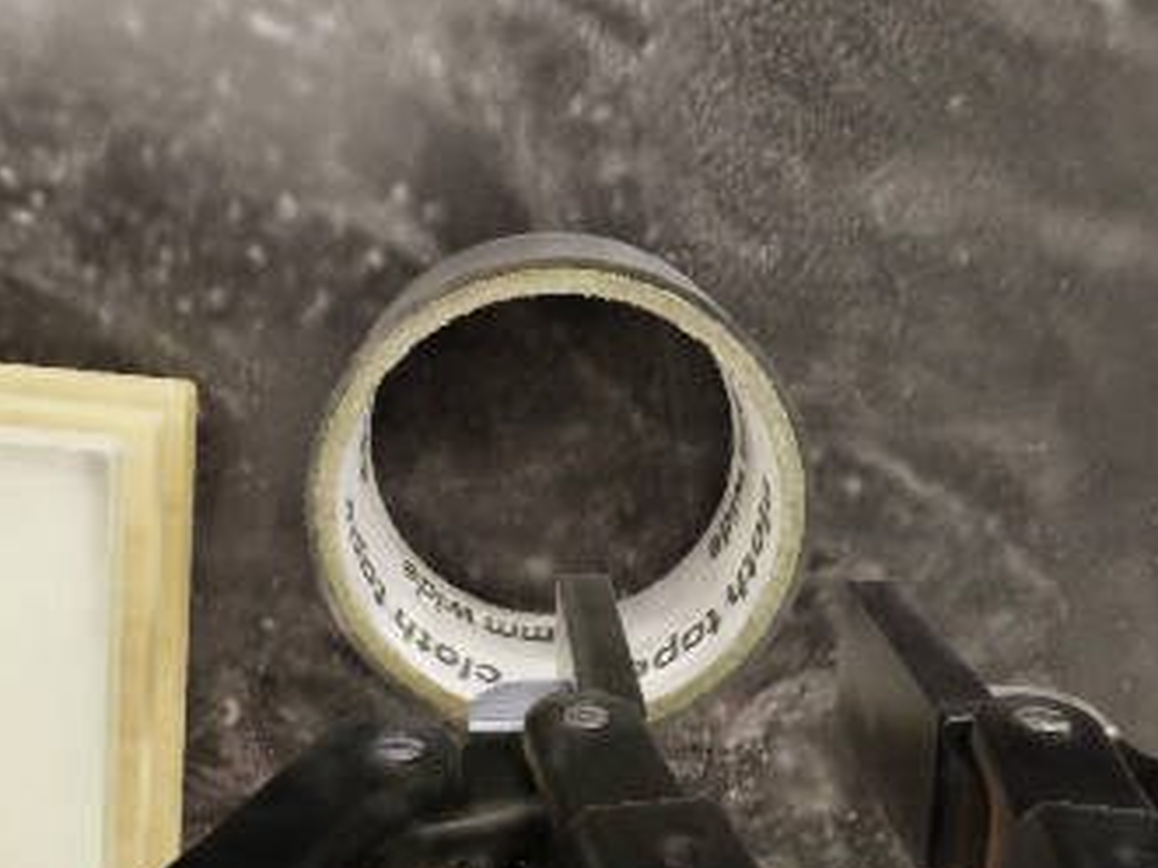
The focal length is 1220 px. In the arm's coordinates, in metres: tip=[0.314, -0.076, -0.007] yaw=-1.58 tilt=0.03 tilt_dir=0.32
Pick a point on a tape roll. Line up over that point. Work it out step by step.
Tape roll: at (421, 645)
Spot straight below the gripper: (647, 467)
Offset right in the picture ≈ -0.045 m
Offset up in the picture ≈ -0.022 m
Picture right, in the arm's axes = (cos(yaw), sin(yaw)) = (cos(-1.58), sin(-1.58)) = (-0.009, -1.000)
Picture up, in the arm's axes = (-sin(yaw), cos(yaw)) = (1.000, -0.009)
Move = offset right * picture right + offset up * picture up = -0.045 * (-0.009, -1.000) + (-0.022) * (1.000, -0.009) = (-0.022, 0.045) m
Target = tip + move = (0.314, -0.076) + (-0.022, 0.045) = (0.292, -0.031) m
Distance to move = sqrt((-0.022)^2 + 0.045^2) = 0.050 m
Lined up to begin with (within 0.02 m)? 0.050 >= 0.02, so no
